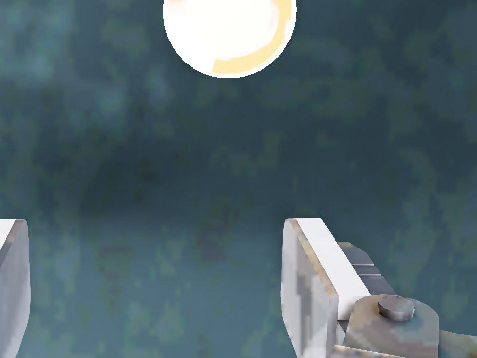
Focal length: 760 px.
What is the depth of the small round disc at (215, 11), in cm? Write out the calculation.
Physical size ≈ 3.0 cm
Edges: (163, 11), (296, 11)
Size in the image = 296 − 163 = 133 px
Depth = focal length × physical size / size in the image = 760 × 3.0 / 133 = 17.1 cm
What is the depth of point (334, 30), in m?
0.17
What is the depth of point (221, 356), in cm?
19.3
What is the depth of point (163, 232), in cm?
18.5
